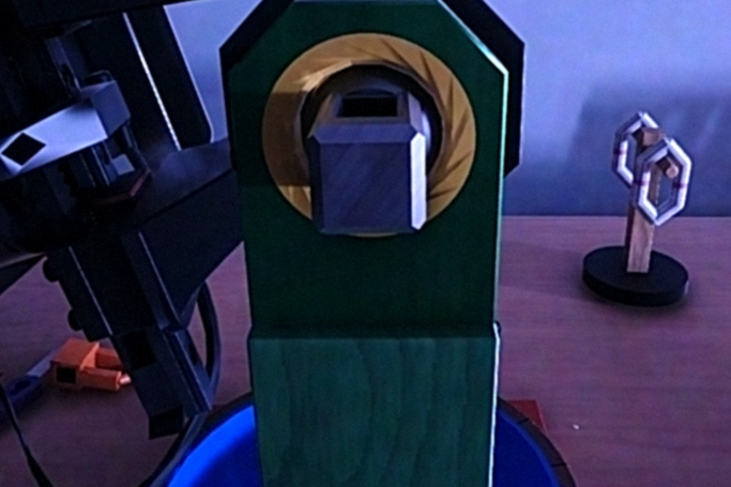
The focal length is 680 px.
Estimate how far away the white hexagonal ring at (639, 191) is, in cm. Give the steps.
Actual span ≈ 4.7 cm
Opposite edges: (653, 224), (667, 138)
Span in the image = sqrt((667 - 653)^2 + (224 - 138)^2) = 87 px
Depth = focal length * actual span / span in the image = 680 * 4.7 / 87 = 36.7 cm
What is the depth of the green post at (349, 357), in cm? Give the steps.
Actual span ≈ 2.8 cm
Opposite edges: (248, 357), (497, 357)
Span in the image = 497 - 248 = 249 px
Depth = focal length * actual span / span in the image = 680 * 2.8 / 249 = 7.6 cm
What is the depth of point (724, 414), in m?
0.30
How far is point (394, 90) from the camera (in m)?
0.07
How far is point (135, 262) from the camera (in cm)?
14.5
